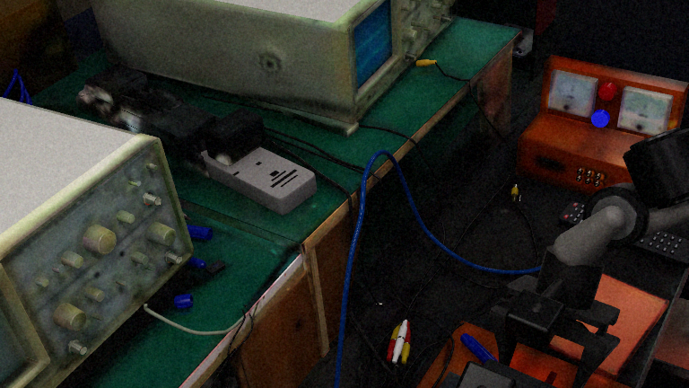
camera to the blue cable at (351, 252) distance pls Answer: about 0.752 meters
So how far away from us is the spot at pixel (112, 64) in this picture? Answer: about 1.131 meters
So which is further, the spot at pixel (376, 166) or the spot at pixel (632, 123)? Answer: the spot at pixel (632, 123)
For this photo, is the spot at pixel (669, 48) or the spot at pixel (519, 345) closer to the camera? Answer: the spot at pixel (519, 345)
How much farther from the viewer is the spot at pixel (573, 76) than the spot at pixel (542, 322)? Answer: about 0.407 meters
